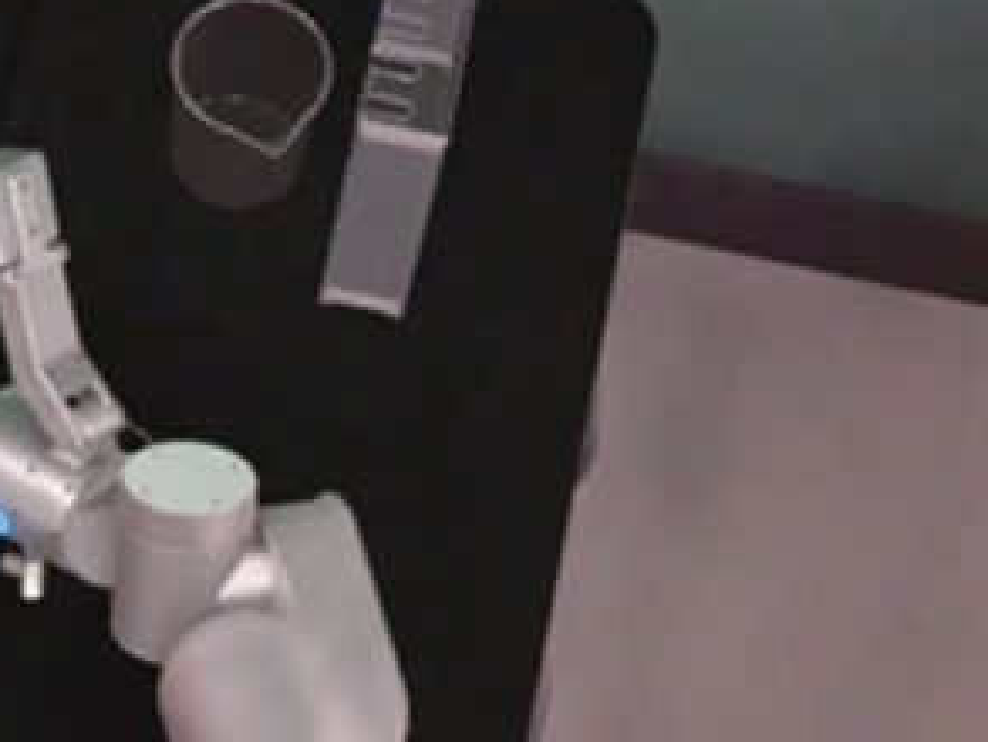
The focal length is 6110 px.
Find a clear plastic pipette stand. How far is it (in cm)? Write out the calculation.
Position in the image: (423, 62)
Edge pixels: (367, 80), (454, 99)
Size in the image = √((454 − 367)² + (99 − 80)²) = 89 px
True size ≈ 4.2 cm
Depth = focal length × true size / size in the image = 6110 × 4.2 / 89 = 288.3 cm
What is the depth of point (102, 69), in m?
3.12
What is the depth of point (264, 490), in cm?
301.7
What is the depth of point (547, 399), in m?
3.04
